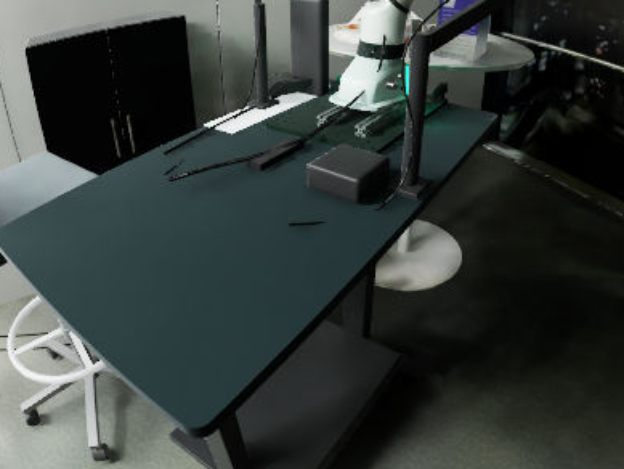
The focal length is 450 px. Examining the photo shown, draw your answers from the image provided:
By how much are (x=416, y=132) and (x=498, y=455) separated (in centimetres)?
117.1

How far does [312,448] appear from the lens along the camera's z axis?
118.7 centimetres

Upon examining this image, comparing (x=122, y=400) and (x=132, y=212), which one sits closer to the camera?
(x=132, y=212)

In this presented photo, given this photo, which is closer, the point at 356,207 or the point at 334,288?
the point at 334,288

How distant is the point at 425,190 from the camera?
804 mm

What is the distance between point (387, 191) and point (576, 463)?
1.233 m

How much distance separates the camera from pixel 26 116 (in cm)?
159.0

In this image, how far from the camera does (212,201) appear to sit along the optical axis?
782 millimetres

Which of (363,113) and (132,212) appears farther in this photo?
(363,113)

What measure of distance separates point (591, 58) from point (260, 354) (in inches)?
114.49

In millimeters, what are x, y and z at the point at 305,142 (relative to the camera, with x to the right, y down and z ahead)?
(-15, -205, 990)

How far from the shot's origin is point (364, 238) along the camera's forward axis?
685 mm

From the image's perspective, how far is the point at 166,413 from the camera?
1.436ft

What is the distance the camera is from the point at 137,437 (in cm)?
139.5

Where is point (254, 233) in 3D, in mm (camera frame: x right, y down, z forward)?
(-90, -1, 700)

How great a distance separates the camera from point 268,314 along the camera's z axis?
0.556 meters

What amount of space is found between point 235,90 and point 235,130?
112.4 cm
